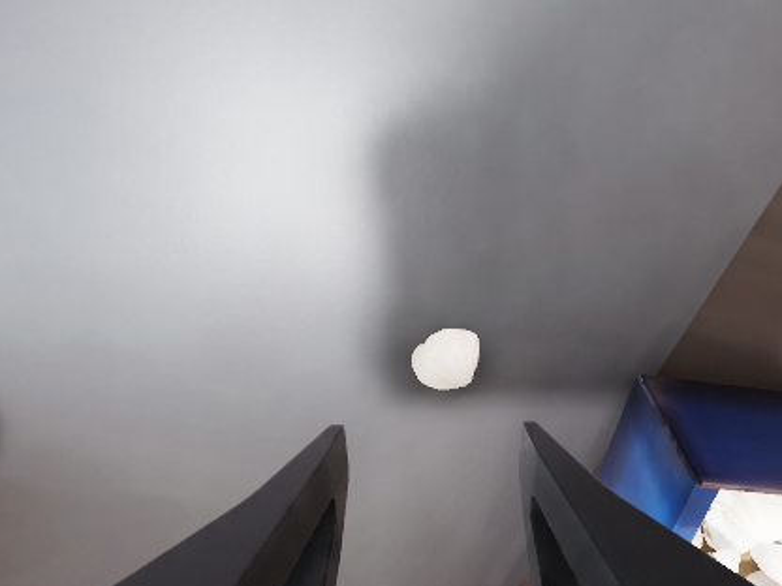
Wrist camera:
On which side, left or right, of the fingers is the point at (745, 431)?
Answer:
right
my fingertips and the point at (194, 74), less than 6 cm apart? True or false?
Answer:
false
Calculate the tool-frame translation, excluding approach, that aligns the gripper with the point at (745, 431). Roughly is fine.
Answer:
right 8 cm, down 1 cm
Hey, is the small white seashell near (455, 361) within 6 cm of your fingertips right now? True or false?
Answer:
true
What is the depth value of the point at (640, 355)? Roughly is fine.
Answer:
~15 cm
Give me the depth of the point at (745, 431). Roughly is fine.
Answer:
~14 cm
